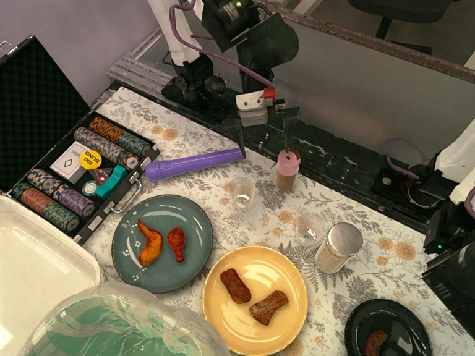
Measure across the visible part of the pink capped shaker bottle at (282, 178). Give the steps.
Real span ≈ 4.6 cm
Edges: (275, 177), (295, 182)
Apparent span = √((295 − 275)² + (182 − 177)²) = 21 px
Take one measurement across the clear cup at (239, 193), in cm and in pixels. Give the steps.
Real span ≈ 5.9 cm
Edges: (228, 193), (254, 193)
Apparent span = 254 − 228 = 26 px
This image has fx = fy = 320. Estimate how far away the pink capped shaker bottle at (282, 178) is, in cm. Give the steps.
Distance = focal length × real span / apparent span = 320 × 4.6 / 21 = 70.1 cm
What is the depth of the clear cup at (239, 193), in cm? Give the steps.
Distance = focal length × real span / apparent span = 320 × 5.9 / 26 = 72.6 cm
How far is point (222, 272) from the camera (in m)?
0.666
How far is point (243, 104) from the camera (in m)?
0.500
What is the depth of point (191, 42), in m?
0.729
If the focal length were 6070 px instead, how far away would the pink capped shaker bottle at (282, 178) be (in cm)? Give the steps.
Distance = focal length × real span / apparent span = 6070 × 4.6 / 21 = 1329.6 cm
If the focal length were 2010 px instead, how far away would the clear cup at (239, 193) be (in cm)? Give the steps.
Distance = focal length × real span / apparent span = 2010 × 5.9 / 26 = 456.1 cm
